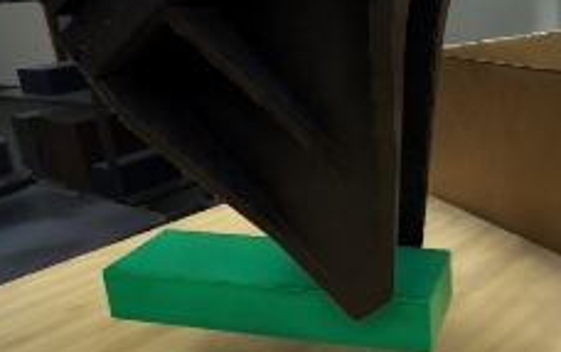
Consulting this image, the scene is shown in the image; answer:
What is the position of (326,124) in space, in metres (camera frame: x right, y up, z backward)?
(0.010, 0.011, -0.129)

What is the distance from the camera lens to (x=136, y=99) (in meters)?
0.132

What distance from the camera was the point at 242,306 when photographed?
0.524ft

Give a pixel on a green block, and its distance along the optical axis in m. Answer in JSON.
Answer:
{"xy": [259, 272], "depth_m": 0.162}

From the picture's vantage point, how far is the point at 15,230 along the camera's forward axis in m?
0.496

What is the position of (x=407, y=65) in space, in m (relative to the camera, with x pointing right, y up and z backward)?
(0.033, 0.029, -0.153)

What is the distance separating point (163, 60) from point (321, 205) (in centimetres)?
4.6

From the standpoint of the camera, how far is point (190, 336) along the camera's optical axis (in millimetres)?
209

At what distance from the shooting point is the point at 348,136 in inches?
5.04

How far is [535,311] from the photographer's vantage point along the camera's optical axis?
0.180m

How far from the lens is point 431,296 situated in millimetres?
139

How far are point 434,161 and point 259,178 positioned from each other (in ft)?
0.531

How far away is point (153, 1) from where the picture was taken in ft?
0.383

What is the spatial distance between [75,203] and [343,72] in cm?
45.4

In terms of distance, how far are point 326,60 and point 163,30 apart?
3.2 centimetres
